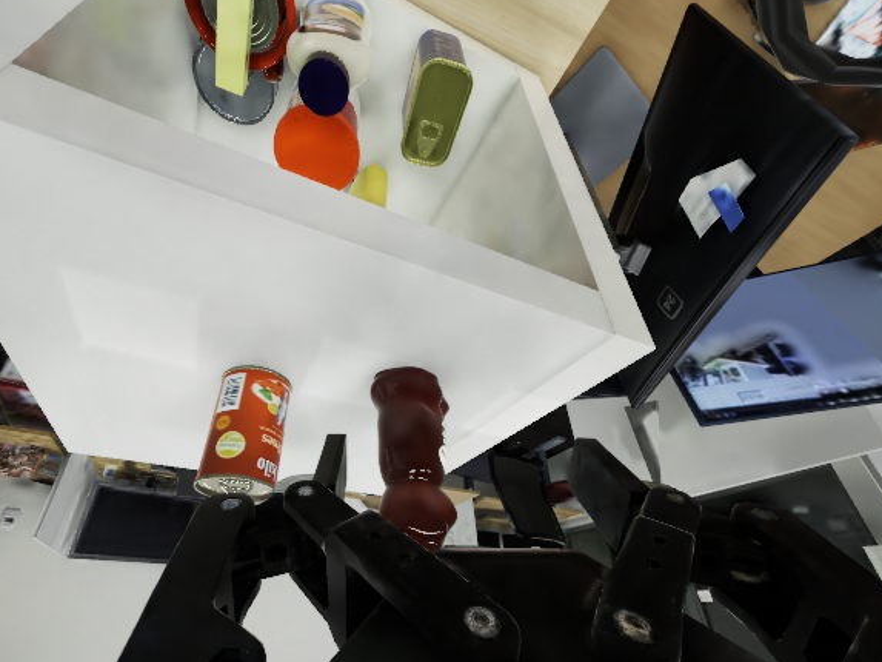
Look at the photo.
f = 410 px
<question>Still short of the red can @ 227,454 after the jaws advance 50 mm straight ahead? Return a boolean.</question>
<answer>true</answer>
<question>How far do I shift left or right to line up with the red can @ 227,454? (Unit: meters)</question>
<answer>left: 0.129 m</answer>
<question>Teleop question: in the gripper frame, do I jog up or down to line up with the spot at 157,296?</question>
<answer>up</answer>
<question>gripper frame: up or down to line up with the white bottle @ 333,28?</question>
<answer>up</answer>
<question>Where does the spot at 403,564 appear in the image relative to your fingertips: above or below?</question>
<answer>below</answer>
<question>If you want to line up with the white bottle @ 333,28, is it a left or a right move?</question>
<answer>left</answer>
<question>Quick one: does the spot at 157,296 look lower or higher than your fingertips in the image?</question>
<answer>higher</answer>
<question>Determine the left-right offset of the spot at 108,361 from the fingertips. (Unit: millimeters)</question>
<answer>left: 228 mm</answer>
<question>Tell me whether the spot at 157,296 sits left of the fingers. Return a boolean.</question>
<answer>true</answer>
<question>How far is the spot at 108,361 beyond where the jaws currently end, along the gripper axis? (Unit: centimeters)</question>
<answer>~13.1 cm</answer>
